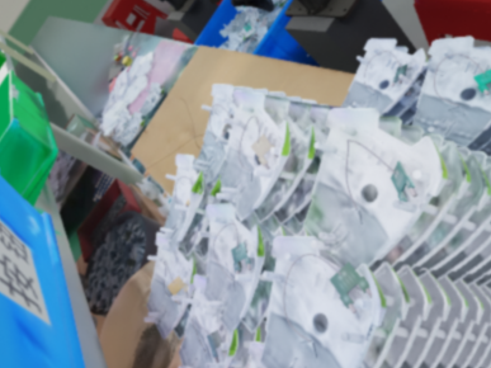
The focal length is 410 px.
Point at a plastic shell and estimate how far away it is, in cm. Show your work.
Position in the image: (345, 234)
Edge pixels: (331, 257), (393, 136)
Size in pixels = √((393 − 331)² + (257 − 136)²) = 136 px
Actual size ≈ 10.1 cm
Distance = focal length × actual size ÷ size in pixels = 410 × 10.1 ÷ 136 = 30.4 cm
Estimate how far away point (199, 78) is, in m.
1.147
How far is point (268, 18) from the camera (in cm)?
132.0
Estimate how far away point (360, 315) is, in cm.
27.1
